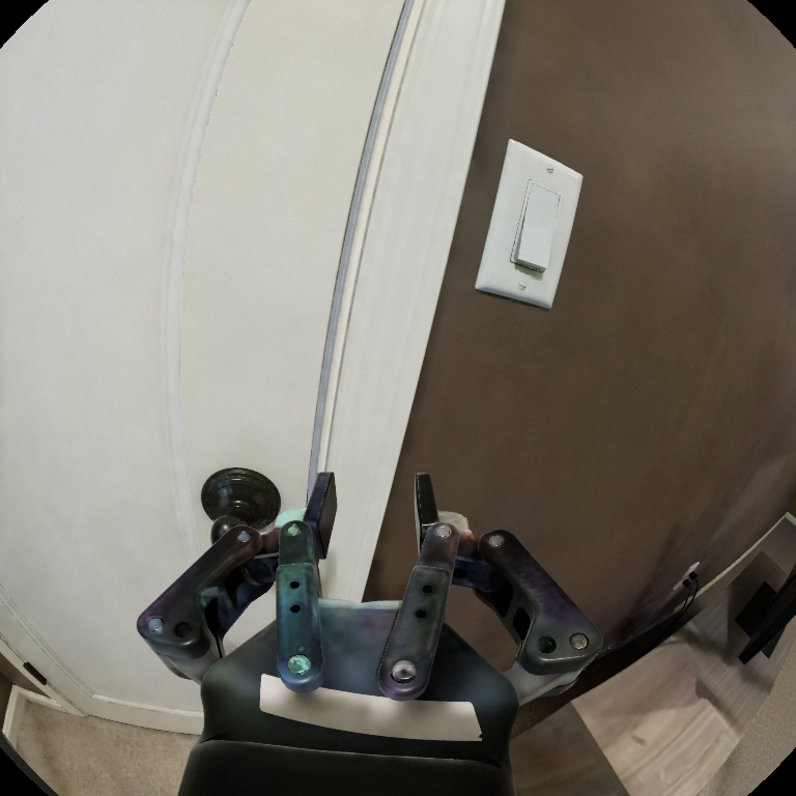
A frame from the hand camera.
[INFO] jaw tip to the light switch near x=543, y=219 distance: 22.2 centimetres.
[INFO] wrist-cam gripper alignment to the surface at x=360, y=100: Left: 1.3 centimetres / up: 21.1 centimetres.
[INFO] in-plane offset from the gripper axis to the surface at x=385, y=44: Right: 0.2 centimetres / up: 25.8 centimetres.
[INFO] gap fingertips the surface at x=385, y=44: 27.5 centimetres.
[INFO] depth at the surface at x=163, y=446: 25.0 centimetres.
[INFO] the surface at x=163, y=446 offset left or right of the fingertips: Left: 17.8 centimetres.
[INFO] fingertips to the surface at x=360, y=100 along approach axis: 9.3 centimetres.
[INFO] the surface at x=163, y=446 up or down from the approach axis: Down.
